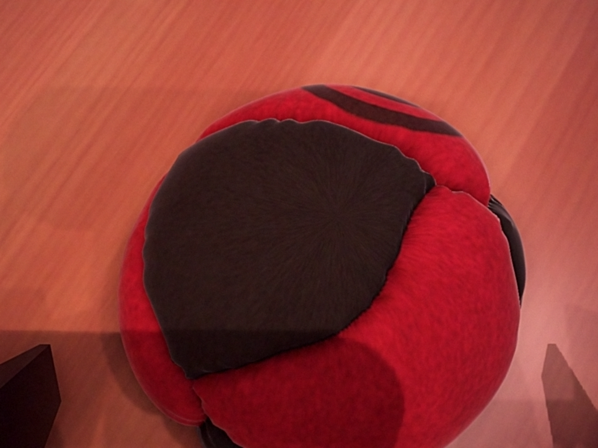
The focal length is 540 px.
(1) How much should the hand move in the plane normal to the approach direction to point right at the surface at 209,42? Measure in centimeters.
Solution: The alignment correction needed for the surface at 209,42 in the gripper's own frame is 2.8 centimeters to the left and 4.5 centimeters up.
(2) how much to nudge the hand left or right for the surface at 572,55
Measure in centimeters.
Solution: Looks like 5.2 centimeters to the right.
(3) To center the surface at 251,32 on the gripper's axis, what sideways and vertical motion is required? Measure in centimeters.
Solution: It's 1.9 centimeters to the left and 4.7 centimeters up.
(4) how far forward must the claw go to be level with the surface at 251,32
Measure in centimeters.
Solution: 6.2 centimeters.
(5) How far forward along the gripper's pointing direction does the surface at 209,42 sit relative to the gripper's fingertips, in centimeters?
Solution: 6.1 centimeters more.
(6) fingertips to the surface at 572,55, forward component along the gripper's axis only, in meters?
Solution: The surface at 572,55: 0.059 meters.
